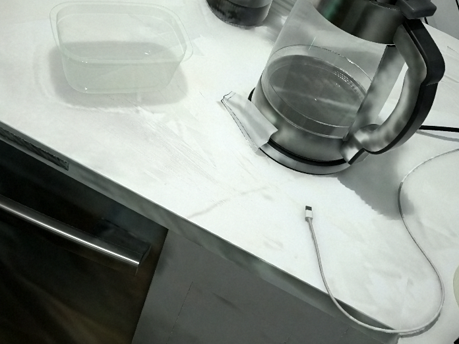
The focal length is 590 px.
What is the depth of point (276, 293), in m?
0.65
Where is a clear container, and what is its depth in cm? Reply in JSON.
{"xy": [119, 50], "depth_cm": 75.7}
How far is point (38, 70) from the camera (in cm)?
69.3
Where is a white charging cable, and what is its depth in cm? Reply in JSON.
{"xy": [309, 215], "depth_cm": 65.7}
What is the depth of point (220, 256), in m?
0.63
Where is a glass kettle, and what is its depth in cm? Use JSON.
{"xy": [324, 42], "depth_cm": 60.4}
